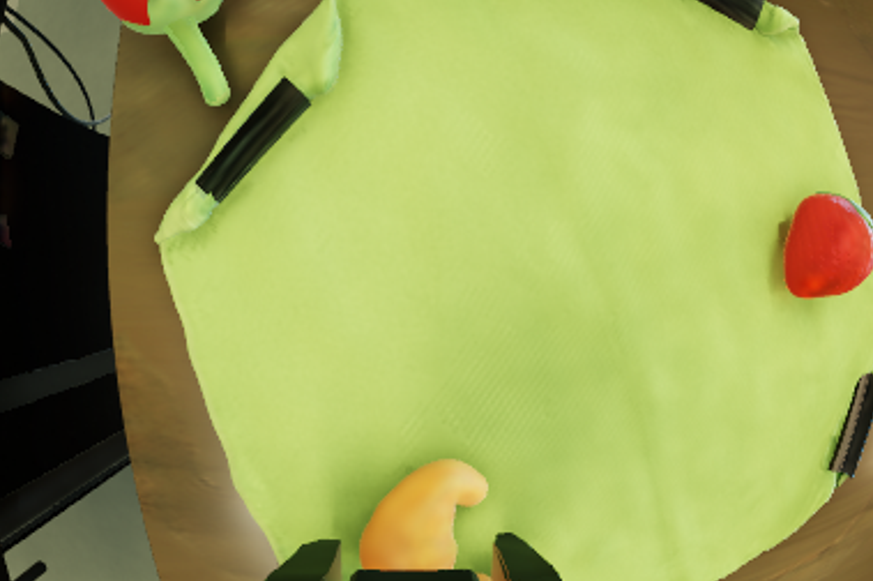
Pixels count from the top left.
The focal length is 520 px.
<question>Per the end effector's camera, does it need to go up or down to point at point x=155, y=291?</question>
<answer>The answer is up.</answer>
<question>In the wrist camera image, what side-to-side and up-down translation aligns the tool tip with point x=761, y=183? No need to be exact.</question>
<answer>Roughly 6 inches right and 5 inches up.</answer>
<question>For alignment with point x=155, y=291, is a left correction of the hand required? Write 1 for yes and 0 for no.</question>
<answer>1</answer>
